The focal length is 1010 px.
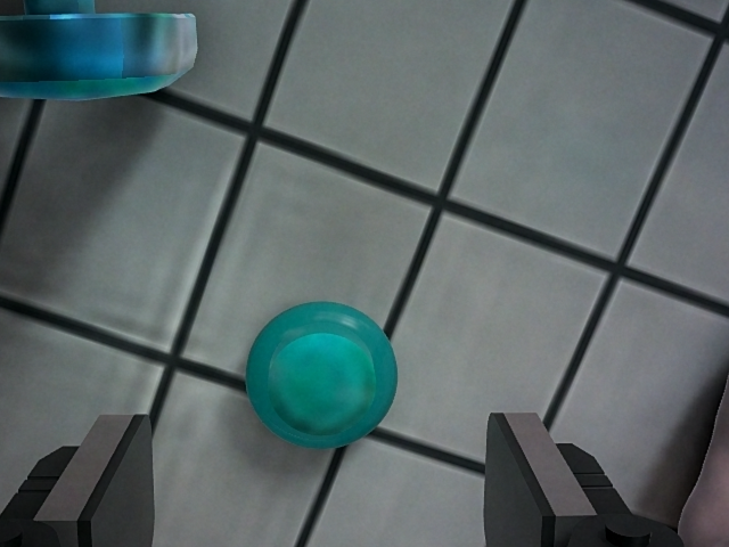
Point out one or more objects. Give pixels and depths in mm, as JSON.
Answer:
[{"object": "small teal disc", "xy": [351, 389], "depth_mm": 189}]

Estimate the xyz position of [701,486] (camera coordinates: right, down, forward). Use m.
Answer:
(0.064, 0.040, 0.191)

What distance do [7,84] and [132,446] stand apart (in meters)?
0.05

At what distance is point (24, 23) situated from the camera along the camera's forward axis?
13.8 cm

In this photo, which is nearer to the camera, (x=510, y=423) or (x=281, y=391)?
(x=510, y=423)

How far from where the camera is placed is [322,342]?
0.614 feet

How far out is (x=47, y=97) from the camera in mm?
145

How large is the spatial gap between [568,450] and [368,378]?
0.05 metres

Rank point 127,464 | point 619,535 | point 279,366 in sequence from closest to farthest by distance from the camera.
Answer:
point 619,535
point 127,464
point 279,366

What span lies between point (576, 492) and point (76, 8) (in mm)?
98

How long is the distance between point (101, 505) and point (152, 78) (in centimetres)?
6.4

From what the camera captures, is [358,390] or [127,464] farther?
[358,390]

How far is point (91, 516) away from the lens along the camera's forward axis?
11.7cm

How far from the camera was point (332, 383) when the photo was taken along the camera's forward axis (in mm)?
188

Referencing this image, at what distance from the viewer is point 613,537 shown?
0.11 metres

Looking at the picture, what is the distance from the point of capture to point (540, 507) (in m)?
0.12

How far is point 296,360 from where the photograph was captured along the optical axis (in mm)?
187

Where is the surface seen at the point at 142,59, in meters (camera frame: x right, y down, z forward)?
(-0.032, -0.031, 0.147)
